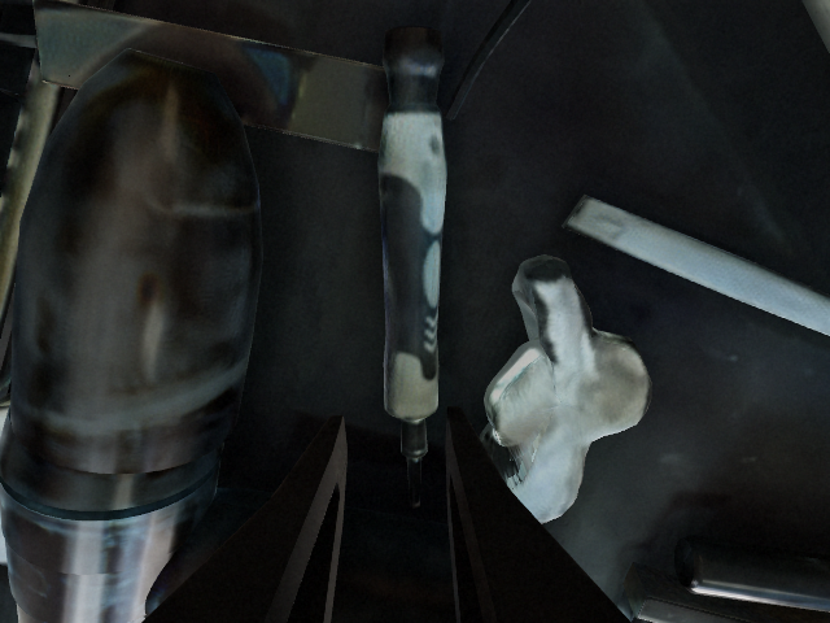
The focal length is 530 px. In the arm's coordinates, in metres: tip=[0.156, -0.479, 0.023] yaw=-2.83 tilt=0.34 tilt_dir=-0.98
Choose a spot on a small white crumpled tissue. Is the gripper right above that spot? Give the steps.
Small white crumpled tissue: pixel (545, 406)
Spot straight below the gripper: (404, 391)
Gap right in the picture ≈ 0.038 m
Gap up in the picture ≈ 0.001 m
Picture right, in the arm's axes = (cos(yaw), sin(yaw)) = (cos(-2.83), sin(-2.83)) = (-0.952, -0.307)
Picture up, in the arm's axes = (-sin(yaw), cos(yaw)) = (0.307, -0.952)
Move = gap right × picture right + gap up × picture up = 0.038 × (-0.952, -0.307) + 0.001 × (0.307, -0.952) = (-0.036, -0.013) m
Goal = tip + move = (0.156, -0.479) + (-0.036, -0.013) = (0.120, -0.492) m
Length of the move = √((-0.036)² + (-0.013)²) = 0.038 m
Lined up (within 0.02 m)? 0.038 ≥ 0.02, so no
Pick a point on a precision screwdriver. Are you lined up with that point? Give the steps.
Precision screwdriver: pixel (403, 174)
Spot straight below the gripper: (404, 391)
Gap right in the picture ≈ 0.001 m
Gap up in the picture ≈ 0.059 m
Picture right, in the arm's axes = (cos(yaw), sin(yaw)) = (cos(-2.83), sin(-2.83)) = (-0.952, -0.307)
Picture up, in the arm's axes = (-sin(yaw), cos(yaw)) = (0.307, -0.952)
Move = gap right × picture right + gap up × picture up = 0.001 × (-0.952, -0.307) + 0.059 × (0.307, -0.952) = (0.017, -0.056) m
Goal = tip + move = (0.156, -0.479) + (0.017, -0.056) = (0.173, -0.535) m
Length of the move = √(0.017² + (-0.056)²) = 0.059 m
Lined up (within 0.02 m)? 0.059 ≥ 0.02, so no
